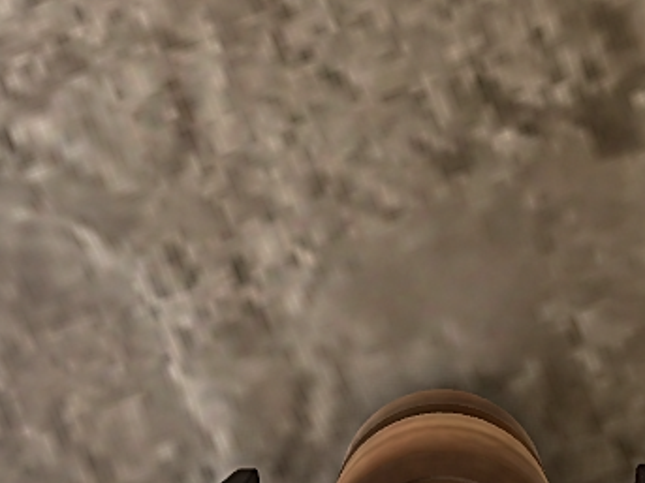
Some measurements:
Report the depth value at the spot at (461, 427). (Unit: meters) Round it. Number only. 0.10
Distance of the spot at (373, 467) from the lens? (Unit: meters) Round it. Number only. 0.09
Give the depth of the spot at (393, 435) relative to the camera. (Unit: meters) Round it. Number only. 0.10
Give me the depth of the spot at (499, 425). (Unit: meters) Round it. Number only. 0.10
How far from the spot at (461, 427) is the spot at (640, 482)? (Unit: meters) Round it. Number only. 0.03
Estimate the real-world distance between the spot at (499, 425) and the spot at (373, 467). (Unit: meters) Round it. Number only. 0.02
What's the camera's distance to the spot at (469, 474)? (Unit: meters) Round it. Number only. 0.09
